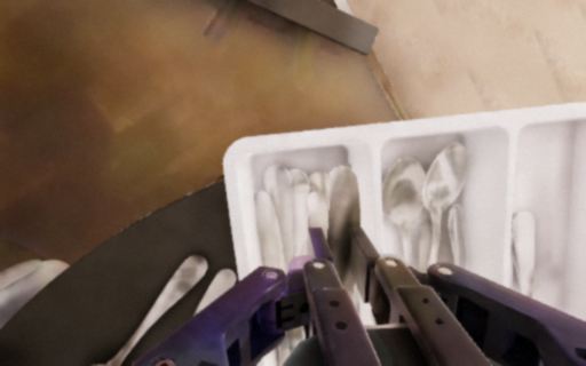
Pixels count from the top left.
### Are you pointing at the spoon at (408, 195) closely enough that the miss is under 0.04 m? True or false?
false

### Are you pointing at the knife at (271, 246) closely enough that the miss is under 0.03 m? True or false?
false

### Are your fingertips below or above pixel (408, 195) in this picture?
Below.

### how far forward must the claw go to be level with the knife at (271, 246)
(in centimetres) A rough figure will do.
Roughly 8 cm.

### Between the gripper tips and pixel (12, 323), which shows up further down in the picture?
Pixel (12, 323).

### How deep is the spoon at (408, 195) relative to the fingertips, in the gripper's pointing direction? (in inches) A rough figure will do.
Roughly 3 in.

